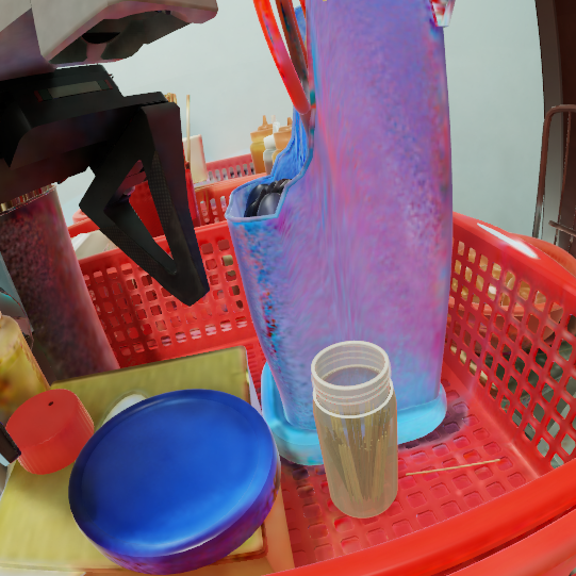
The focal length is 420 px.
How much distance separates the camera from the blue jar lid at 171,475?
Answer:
approx. 12.9 cm
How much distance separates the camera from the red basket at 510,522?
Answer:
approx. 8.7 cm
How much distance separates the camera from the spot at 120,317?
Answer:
approx. 37.7 cm
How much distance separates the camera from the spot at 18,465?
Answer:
approx. 15.3 cm
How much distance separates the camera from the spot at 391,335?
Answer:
approx. 22.7 cm
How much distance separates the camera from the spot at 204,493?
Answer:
approx. 12.1 cm
